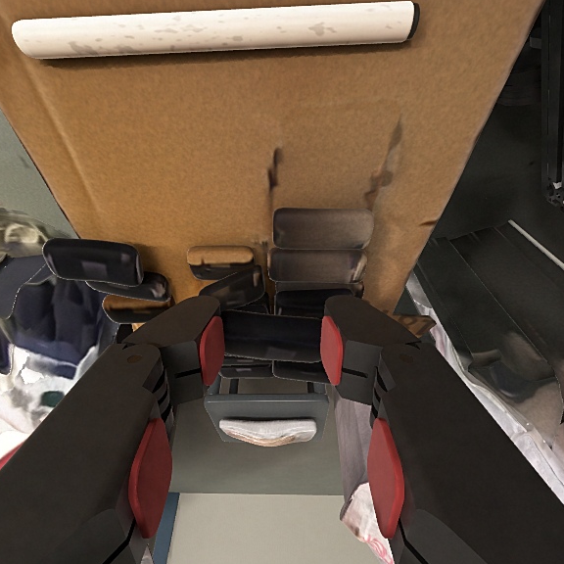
Q1. Along whichever side is longest, how long is the white tube @ (x=198, y=33)?
1) 26.7 inches
2) 15.3 inches
3) 8.8 inches
4) 46.4 inches
A1. 3

Q2. What's the depth of the black rounded block @ (x=237, y=331) in this frame?
1) 13.2 inches
2) 6.9 inches
3) 1.9 inches
4) 3.7 inches
A2. 2

